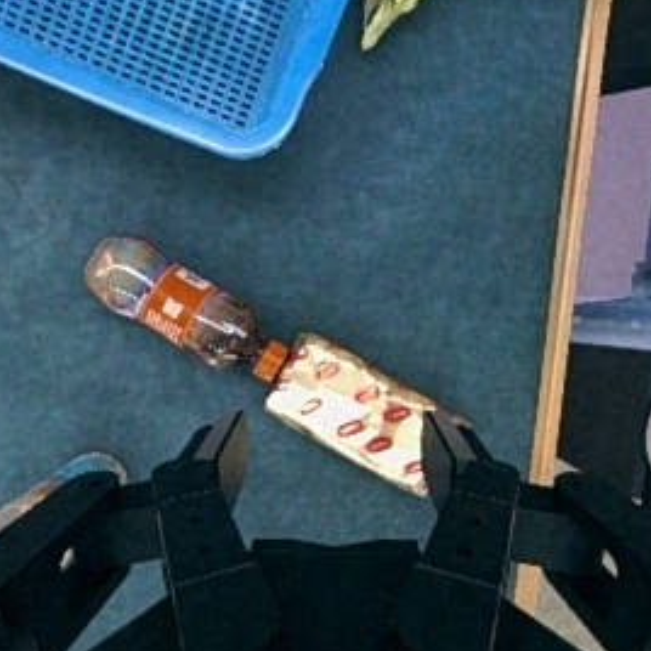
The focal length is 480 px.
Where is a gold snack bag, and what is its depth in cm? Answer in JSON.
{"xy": [389, 414], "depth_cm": 38.9}
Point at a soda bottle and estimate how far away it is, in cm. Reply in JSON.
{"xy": [185, 319], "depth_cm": 35.2}
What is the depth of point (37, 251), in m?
0.395
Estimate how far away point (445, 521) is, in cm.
8.4
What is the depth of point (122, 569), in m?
0.111
